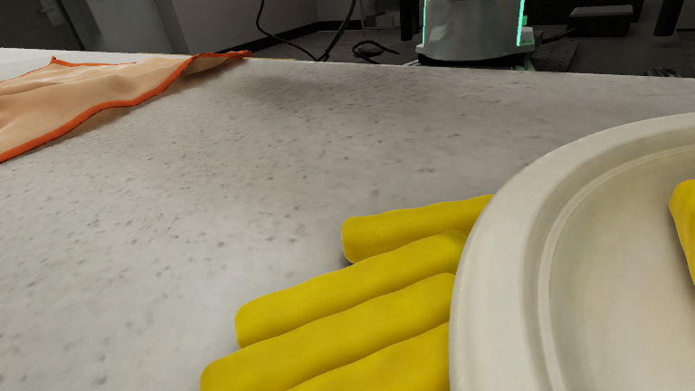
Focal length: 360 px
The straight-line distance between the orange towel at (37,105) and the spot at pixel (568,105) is 31.0 centimetres.
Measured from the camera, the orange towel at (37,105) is 23.6 centimetres away.
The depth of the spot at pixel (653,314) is 6.9 centimetres.
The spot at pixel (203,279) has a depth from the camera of 9.6 centimetres.
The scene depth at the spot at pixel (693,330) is 6.5 centimetres.
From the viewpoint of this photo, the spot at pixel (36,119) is 22.2 centimetres away.
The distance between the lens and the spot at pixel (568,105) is 16.2 centimetres.
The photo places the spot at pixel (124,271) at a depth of 10.3 centimetres.
